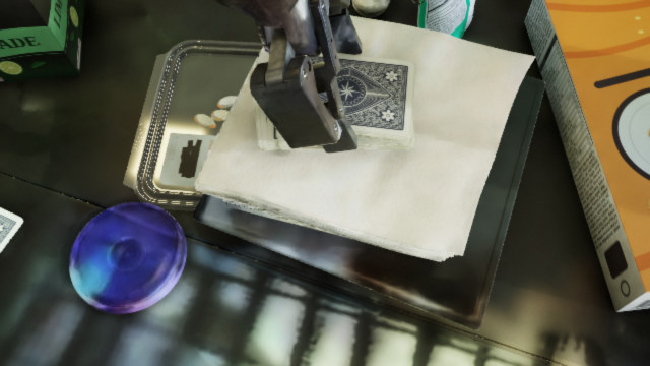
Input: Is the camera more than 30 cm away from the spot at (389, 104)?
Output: Yes.
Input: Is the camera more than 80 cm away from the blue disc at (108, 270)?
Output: No.
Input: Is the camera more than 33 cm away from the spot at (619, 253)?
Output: Yes.
